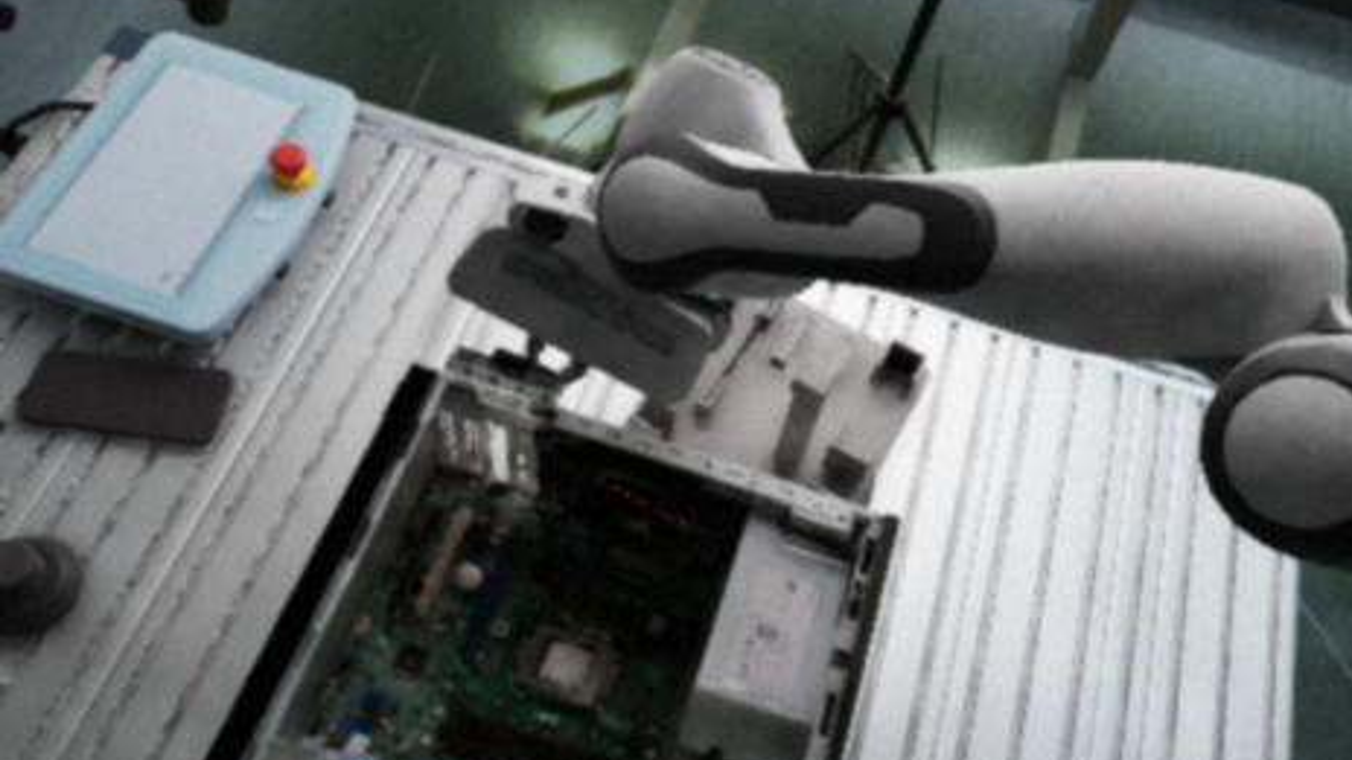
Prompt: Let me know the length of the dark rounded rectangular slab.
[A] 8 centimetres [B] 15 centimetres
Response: B

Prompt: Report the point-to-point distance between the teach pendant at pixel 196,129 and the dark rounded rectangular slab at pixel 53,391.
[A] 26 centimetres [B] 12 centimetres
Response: A

